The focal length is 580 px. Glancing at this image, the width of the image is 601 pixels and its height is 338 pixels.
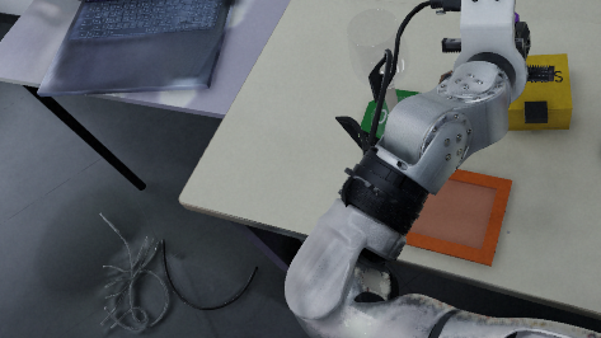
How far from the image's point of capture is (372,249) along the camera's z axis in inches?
17.01

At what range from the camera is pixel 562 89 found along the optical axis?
2.185 ft

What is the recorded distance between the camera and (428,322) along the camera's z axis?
1.186 ft

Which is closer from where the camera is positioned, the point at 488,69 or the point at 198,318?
the point at 488,69

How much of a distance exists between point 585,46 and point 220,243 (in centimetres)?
116.7

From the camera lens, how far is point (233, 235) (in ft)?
5.476

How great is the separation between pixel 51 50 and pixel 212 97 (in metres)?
0.446

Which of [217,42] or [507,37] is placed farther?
[217,42]

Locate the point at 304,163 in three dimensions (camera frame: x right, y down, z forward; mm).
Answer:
(6, -8, 779)

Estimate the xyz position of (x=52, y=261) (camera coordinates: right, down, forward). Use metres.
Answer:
(-0.717, 0.266, 1.807)

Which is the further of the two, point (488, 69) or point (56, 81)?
point (56, 81)

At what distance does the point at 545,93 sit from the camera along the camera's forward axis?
2.199 ft

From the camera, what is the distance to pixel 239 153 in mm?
819

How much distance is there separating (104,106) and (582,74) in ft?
5.616

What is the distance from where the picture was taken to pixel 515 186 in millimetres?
674

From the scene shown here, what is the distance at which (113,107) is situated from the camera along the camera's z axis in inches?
81.25

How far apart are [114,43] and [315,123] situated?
634 mm
